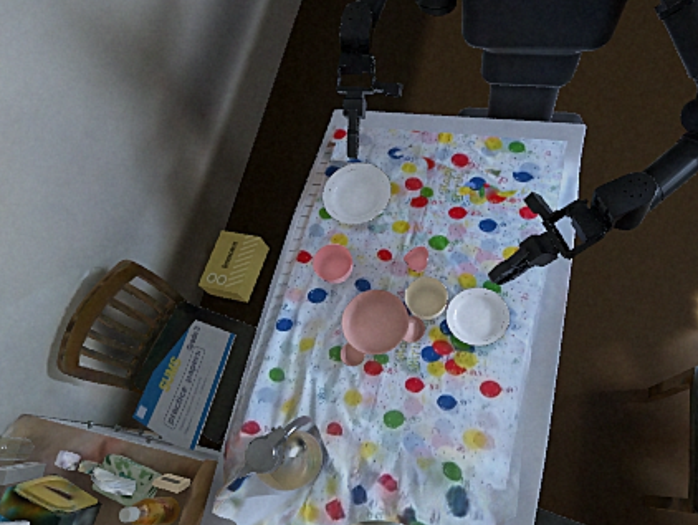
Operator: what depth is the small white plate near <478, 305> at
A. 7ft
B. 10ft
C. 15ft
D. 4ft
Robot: D
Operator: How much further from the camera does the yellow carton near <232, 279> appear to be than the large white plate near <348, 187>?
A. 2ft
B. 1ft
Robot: A
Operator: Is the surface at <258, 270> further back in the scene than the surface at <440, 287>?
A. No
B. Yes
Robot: B
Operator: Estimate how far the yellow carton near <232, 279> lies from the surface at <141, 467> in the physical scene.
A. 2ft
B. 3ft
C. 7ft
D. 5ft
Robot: B
